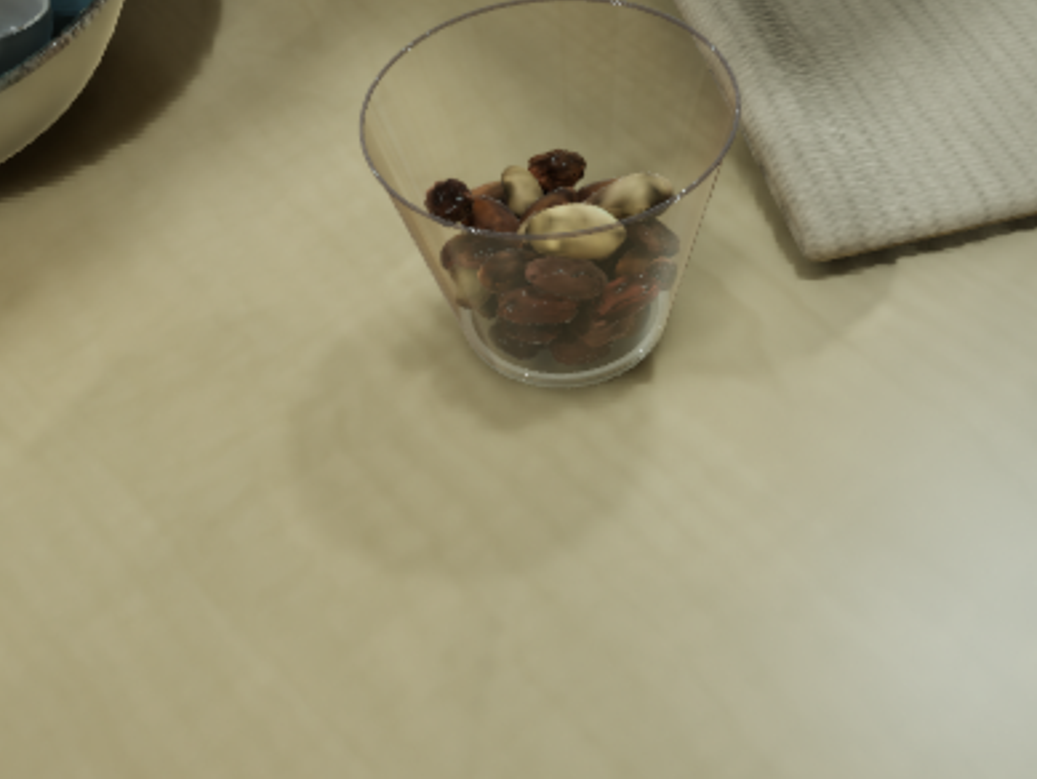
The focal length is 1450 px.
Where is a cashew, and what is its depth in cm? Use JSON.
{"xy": [526, 190], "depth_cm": 37.2}
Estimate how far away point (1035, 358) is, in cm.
35.0
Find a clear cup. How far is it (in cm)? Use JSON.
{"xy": [518, 316], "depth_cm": 33.4}
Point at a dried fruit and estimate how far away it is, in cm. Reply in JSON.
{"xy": [563, 169], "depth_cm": 37.5}
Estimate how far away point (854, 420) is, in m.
0.344
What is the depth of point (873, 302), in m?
0.369
